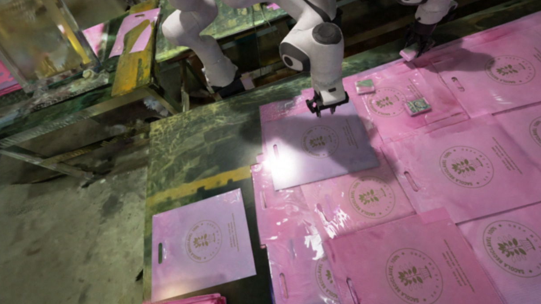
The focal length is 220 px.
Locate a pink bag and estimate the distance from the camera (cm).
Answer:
(483, 179), 74.3 cm

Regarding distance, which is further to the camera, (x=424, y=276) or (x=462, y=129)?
(x=462, y=129)

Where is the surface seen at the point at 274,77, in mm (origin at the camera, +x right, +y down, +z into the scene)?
(37, -740, 2219)

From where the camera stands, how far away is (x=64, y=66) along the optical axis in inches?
56.21

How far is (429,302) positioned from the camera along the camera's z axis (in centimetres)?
64.9

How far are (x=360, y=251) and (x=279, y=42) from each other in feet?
7.427

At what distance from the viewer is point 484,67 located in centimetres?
90.3

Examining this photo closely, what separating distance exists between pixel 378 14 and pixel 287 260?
2533mm

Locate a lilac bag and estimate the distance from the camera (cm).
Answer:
(319, 153), 91.4 cm

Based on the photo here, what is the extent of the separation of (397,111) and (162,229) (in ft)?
3.605

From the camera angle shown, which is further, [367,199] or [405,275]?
[367,199]

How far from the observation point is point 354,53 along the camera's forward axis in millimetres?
2122

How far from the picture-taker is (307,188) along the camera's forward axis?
34.30 inches

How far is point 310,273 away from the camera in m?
0.750

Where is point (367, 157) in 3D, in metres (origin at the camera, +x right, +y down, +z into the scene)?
(0.374, 0.021, 0.863)

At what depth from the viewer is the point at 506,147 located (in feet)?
2.519

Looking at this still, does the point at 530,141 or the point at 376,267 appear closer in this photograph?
the point at 376,267

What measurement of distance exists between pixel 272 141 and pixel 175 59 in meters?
0.997

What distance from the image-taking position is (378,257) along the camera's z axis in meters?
0.716
